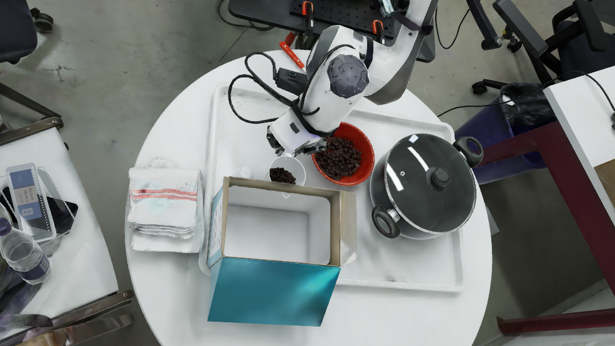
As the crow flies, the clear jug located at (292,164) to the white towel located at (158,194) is 289 mm.
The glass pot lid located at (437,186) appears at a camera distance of 1141 mm.
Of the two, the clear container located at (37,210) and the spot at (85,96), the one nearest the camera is the clear container located at (37,210).
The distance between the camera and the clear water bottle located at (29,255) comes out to 982 mm.
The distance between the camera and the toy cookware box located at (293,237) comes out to 1122 mm.
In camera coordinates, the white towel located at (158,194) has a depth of 1028 mm.
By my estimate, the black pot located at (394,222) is 1110 mm from the camera.
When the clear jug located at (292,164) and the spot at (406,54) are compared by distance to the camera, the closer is the spot at (406,54).
